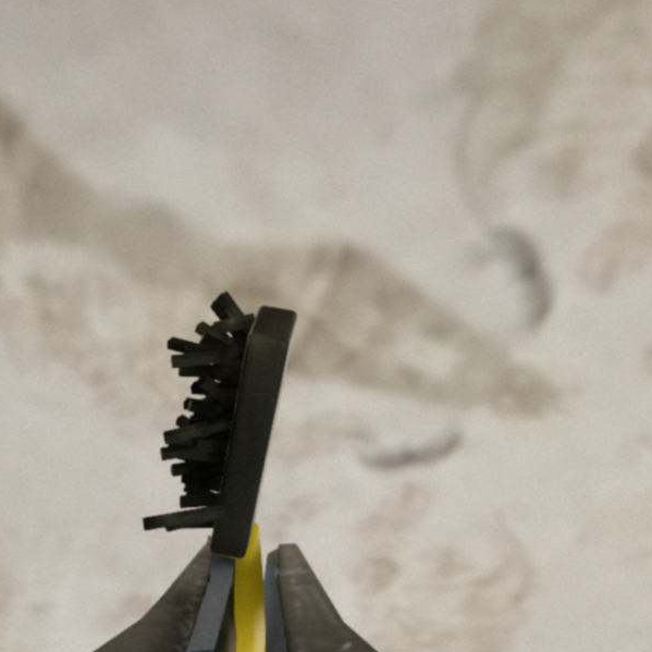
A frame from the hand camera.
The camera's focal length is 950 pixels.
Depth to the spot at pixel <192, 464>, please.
~12.8 cm
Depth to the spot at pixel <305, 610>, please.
~10.8 cm
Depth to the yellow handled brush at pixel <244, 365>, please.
~11.5 cm
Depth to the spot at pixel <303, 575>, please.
~12.3 cm
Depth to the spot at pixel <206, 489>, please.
~13.2 cm
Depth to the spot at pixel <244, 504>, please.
~12.4 cm
